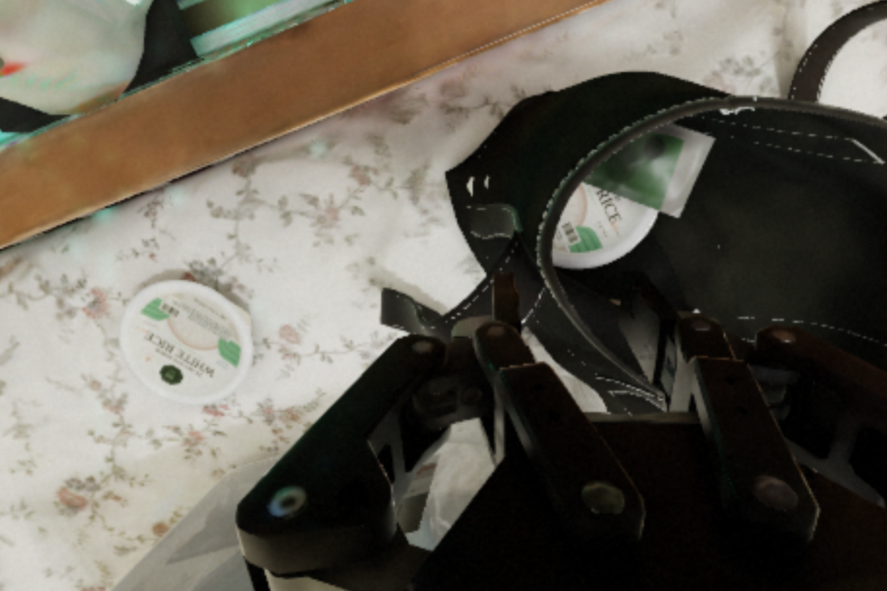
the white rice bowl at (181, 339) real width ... 14 cm
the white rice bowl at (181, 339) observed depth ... 51 cm
